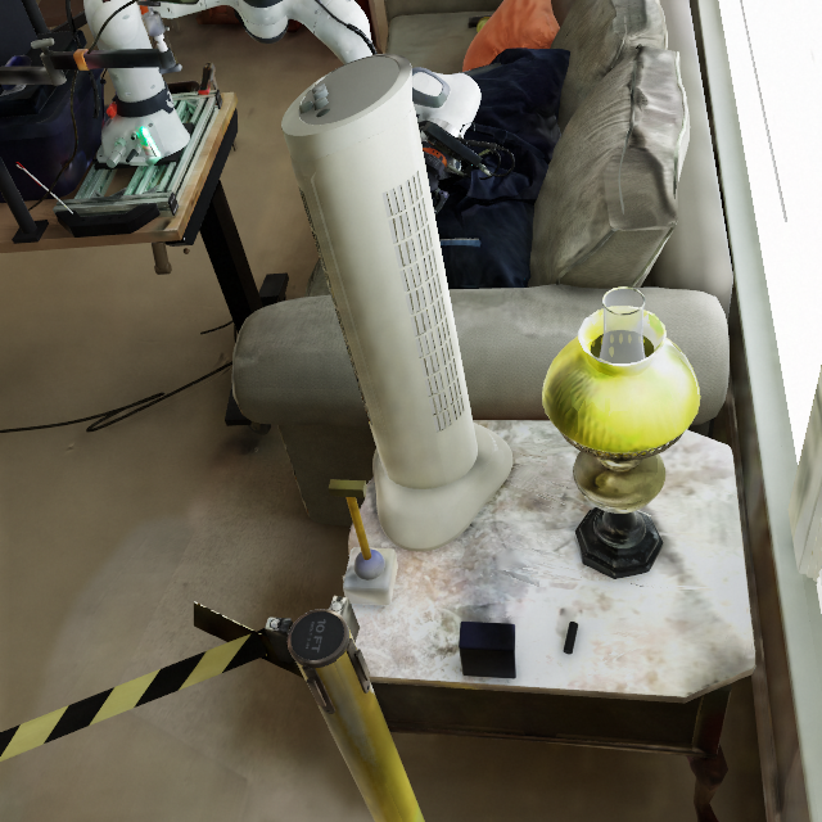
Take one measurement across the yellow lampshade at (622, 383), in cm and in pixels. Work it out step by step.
Actual span ~ 19.2 cm
Endpoints: (558, 428), (677, 345)
Span in pixels = sqrt((677 - 558)**2 + (428 - 345)**2) = 145 px
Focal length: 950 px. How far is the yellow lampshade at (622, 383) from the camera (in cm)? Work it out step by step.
Distance from the camera = focal length * actual span / span in pixels = 950 * 19.2 / 145 = 125.8 cm
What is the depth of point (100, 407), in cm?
277.7
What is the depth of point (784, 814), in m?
1.640
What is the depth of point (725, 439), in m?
2.373
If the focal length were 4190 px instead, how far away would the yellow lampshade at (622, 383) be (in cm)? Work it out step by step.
Distance from the camera = focal length * actual span / span in pixels = 4190 * 19.2 / 145 = 554.8 cm
